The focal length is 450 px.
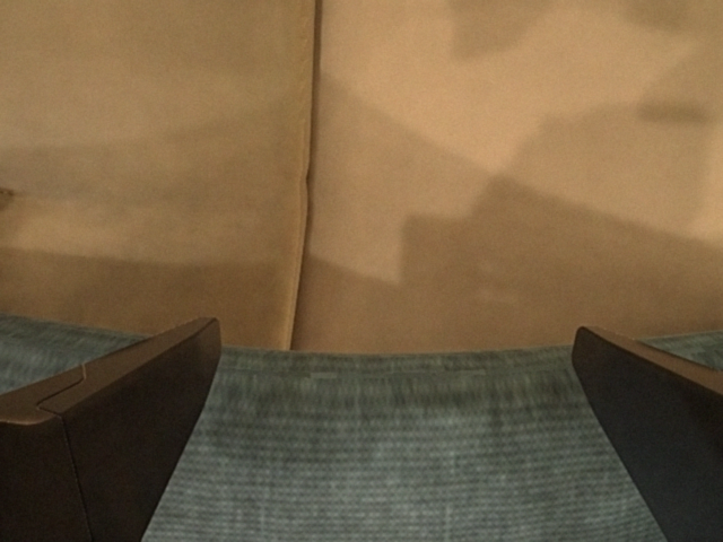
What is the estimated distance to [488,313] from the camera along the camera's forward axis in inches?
10.14

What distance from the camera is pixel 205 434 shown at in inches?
5.35

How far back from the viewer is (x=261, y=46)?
222mm

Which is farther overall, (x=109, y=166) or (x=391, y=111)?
(x=391, y=111)

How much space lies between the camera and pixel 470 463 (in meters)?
0.138

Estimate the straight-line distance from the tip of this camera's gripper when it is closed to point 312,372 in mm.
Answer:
51

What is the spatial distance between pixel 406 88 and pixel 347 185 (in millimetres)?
71

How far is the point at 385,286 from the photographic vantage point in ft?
0.963

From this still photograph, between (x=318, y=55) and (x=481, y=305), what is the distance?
17.5 centimetres

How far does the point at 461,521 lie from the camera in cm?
13.6

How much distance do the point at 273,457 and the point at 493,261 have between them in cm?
15.9

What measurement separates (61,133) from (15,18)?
0.044m

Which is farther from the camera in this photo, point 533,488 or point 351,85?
point 351,85

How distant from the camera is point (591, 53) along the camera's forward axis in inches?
7.38

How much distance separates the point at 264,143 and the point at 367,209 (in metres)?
0.074

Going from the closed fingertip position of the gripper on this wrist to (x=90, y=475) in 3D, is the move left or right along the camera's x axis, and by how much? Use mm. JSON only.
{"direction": "left", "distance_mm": 48}

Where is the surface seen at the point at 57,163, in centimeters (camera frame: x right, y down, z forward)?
(-13.8, -4.9, 20.2)

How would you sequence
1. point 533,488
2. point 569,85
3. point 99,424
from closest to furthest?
1. point 99,424
2. point 533,488
3. point 569,85

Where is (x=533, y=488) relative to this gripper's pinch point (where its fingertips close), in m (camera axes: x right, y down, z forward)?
(0.044, 0.049, 0.025)

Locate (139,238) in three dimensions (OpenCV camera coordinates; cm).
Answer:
(-11.6, -1.7, 23.3)

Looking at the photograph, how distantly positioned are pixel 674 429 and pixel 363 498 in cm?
8.8

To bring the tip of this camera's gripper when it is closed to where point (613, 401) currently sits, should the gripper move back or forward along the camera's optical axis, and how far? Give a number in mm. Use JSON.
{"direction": "back", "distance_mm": 18}

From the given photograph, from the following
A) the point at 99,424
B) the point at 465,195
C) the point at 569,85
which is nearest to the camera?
the point at 99,424

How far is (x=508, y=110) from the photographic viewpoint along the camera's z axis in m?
0.212

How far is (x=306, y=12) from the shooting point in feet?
0.788

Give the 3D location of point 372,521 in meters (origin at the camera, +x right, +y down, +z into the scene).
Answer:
(0.003, 0.075, 0.134)

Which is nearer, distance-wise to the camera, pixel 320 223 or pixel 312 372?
pixel 312 372
